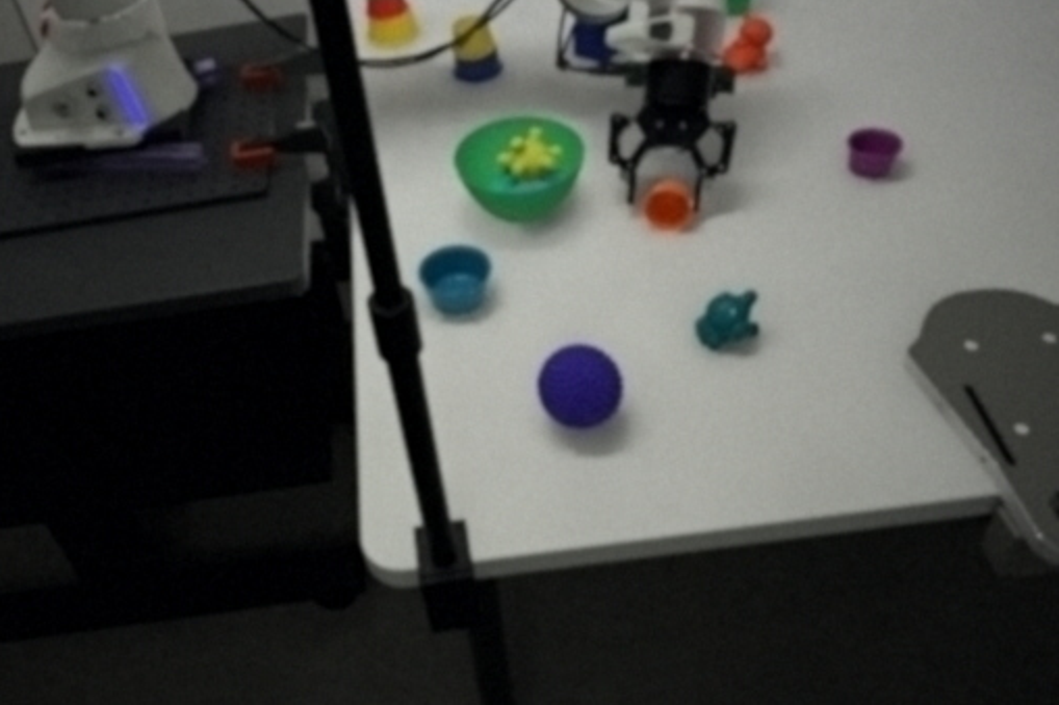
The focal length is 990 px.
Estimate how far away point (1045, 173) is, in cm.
111.5
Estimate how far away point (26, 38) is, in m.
1.84
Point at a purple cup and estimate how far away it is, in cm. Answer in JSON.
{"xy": [872, 144], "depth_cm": 117.3}
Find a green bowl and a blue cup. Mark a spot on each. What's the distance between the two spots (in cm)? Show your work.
Green bowl: pixel (514, 204), depth ~ 112.2 cm
Blue cup: pixel (456, 288), depth ~ 111.7 cm
Offset in the image plane ~ 11.5 cm
Depth offset = 112.2 - 111.7 = 0.5 cm
Distance = sqrt(offset in the image plane**2 + depth offset**2) = sqrt(11.5**2 + 0.5**2) = 11.5 cm
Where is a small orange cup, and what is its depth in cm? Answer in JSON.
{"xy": [658, 211], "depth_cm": 115.5}
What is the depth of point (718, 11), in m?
1.10
